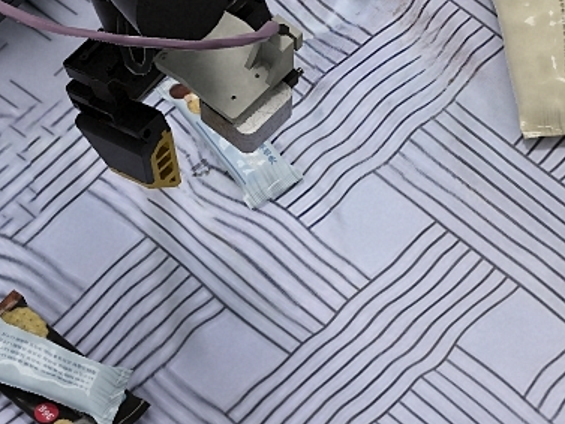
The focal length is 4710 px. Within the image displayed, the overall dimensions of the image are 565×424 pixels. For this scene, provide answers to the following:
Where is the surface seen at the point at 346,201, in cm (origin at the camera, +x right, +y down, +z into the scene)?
(4.1, -0.7, 299.2)

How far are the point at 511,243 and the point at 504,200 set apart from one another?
1.21 inches

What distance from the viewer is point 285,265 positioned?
2.97 metres

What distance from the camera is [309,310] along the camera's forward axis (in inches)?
116.09

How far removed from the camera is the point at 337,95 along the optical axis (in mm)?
3029

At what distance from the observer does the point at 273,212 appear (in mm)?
2988

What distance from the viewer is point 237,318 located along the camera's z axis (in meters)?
2.95

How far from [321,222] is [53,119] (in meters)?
0.19

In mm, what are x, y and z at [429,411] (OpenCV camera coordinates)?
(91, 123, 2910)

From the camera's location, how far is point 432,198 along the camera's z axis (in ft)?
9.80

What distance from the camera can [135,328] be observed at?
293.8 cm

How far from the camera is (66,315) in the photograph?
2950 mm
